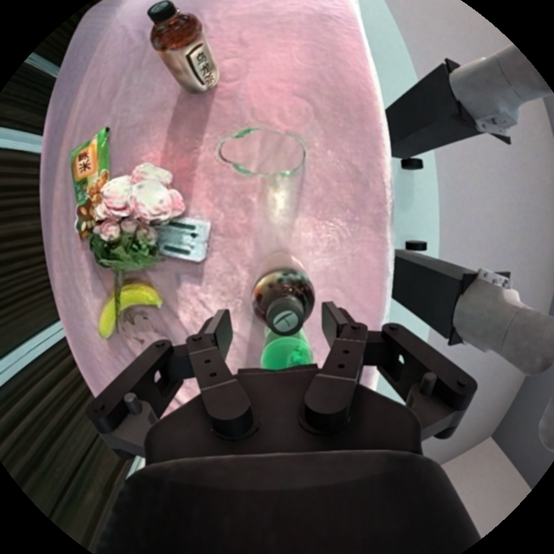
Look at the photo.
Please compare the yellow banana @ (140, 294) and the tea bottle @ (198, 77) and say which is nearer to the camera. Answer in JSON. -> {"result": "tea bottle"}
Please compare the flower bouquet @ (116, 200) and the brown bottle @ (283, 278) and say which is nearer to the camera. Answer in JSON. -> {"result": "brown bottle"}
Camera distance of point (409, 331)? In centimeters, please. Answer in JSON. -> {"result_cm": 9.3}
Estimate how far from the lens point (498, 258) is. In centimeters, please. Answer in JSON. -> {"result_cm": 111.4}
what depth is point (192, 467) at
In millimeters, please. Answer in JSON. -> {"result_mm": 21}
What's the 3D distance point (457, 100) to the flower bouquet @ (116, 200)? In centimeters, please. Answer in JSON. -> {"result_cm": 65.0}
